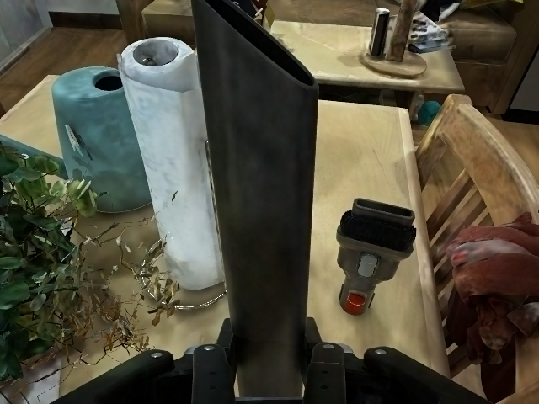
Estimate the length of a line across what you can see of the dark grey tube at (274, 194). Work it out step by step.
Actual span ~ 3.3 cm
Edge pixels: (215, 202), (313, 190)
Span in pixels = sqrt((313 - 215)**2 + (202 - 190)**2) = 99 px
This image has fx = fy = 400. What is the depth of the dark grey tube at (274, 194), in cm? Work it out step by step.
Distance = focal length * actual span / span in pixels = 400 * 3.3 / 99 = 13.3 cm
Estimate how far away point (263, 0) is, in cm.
161.9
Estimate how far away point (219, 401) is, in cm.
10.7
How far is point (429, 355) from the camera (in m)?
0.437
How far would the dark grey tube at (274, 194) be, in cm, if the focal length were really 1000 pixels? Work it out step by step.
Distance = focal length * actual span / span in pixels = 1000 * 3.3 / 99 = 33.3 cm
